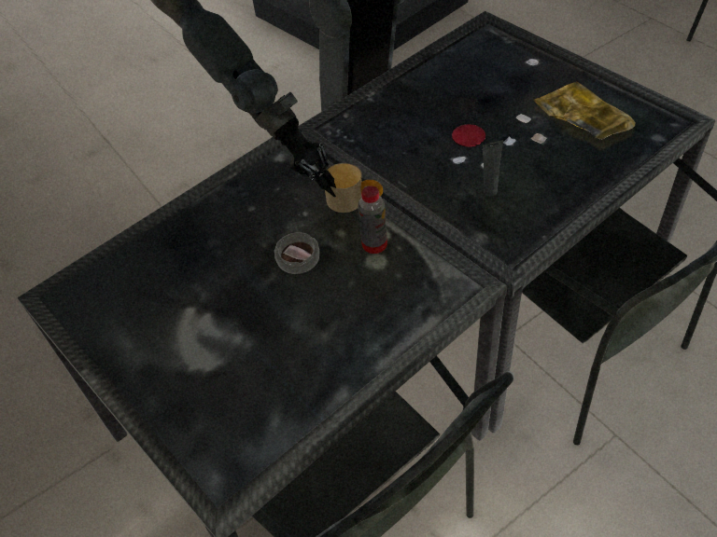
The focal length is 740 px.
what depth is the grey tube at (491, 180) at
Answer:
about 1.81 m
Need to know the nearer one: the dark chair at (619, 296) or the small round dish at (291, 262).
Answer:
the small round dish
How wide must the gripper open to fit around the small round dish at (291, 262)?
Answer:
about 0.10 m
